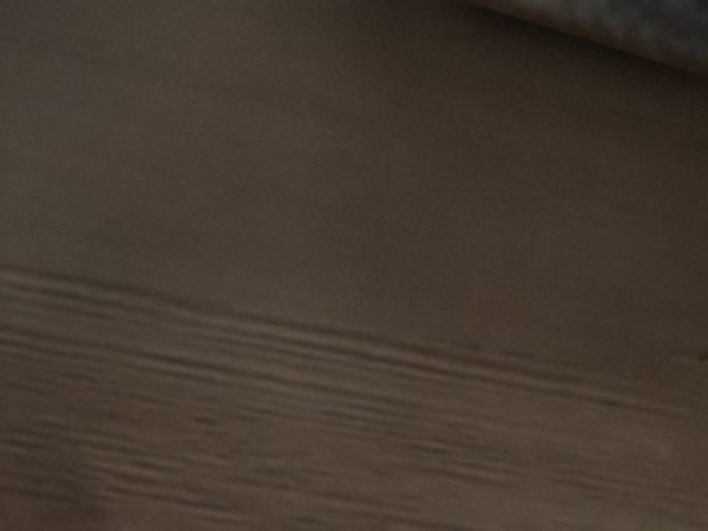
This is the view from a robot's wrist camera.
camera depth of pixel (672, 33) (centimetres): 11.5
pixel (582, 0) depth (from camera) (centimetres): 11.2
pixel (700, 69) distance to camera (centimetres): 12.0
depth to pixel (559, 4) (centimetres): 11.3
